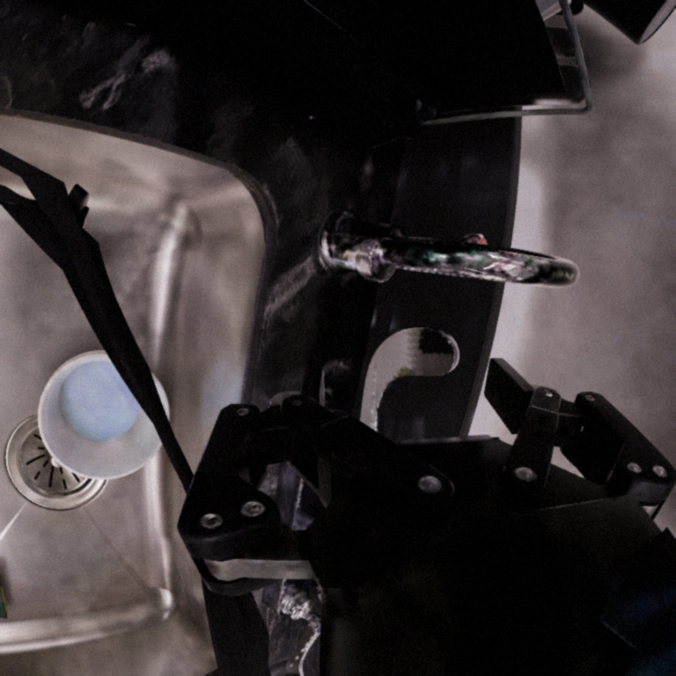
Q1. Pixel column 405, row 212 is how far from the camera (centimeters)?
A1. ~27.4 cm.

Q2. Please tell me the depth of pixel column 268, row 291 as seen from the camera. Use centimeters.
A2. ~21.1 cm.

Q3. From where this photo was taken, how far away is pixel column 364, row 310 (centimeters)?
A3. ~28.6 cm.

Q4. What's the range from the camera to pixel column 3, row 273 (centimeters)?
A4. ~17.8 cm.

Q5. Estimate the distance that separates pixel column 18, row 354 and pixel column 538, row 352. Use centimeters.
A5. ~41.5 cm.

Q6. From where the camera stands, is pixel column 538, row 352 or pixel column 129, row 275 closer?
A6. Pixel column 538, row 352.

